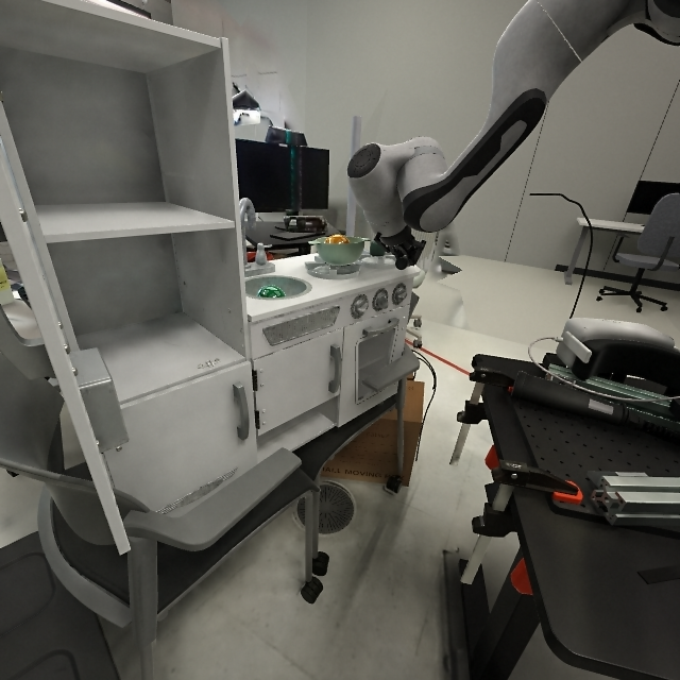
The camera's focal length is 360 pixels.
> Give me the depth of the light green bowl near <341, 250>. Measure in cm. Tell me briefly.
81.3 centimeters from the camera.
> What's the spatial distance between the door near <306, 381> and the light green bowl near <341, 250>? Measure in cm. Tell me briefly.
Best guess: 30.9 centimeters.
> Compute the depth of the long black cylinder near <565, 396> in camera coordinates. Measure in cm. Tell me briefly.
About 60.3 centimeters from the camera.
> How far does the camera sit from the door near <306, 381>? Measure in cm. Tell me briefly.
79.0 centimeters from the camera.
